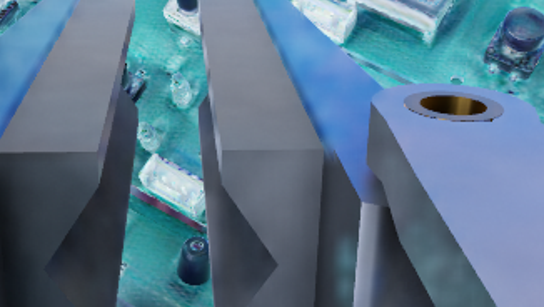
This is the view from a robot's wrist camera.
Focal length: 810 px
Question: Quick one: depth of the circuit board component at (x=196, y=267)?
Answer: 6.4 in

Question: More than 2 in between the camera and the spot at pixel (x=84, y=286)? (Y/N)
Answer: Y

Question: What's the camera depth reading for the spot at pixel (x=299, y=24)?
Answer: 3.8 in

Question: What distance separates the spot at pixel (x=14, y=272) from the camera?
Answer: 2.4 in

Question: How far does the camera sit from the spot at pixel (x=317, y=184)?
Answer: 2.4 in

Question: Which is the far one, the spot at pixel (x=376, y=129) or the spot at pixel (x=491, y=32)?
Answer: the spot at pixel (x=491, y=32)

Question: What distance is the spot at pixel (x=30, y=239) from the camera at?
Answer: 2.3 in

